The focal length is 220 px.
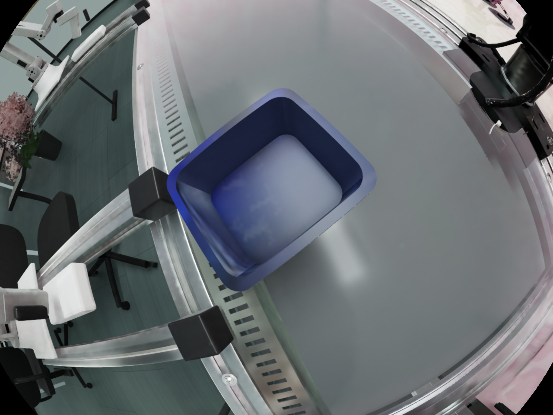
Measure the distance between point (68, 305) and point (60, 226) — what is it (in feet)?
2.795

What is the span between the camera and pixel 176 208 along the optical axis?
0.182 m

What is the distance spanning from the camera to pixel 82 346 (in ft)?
0.481

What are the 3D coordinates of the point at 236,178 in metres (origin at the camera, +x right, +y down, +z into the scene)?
(-0.033, -0.024, 0.176)

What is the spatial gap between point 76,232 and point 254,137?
8.86 inches

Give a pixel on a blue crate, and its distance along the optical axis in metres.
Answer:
[260,219], 0.166 metres

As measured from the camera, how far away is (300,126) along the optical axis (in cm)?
15.3

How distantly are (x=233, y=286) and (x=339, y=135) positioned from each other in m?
0.109

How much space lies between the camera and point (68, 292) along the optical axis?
13.9 cm

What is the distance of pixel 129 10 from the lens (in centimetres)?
31.2

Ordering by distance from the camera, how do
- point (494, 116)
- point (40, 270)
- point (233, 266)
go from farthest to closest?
point (40, 270) > point (494, 116) > point (233, 266)

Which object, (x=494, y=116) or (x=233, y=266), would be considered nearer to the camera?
(x=233, y=266)

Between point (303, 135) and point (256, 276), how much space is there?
0.107 meters

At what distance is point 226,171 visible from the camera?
0.565 feet

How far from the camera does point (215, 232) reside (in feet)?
0.477

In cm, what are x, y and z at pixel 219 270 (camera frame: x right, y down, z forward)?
(-3.3, 3.7, 12.1)

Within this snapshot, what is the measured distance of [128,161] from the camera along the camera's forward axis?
1.188 meters
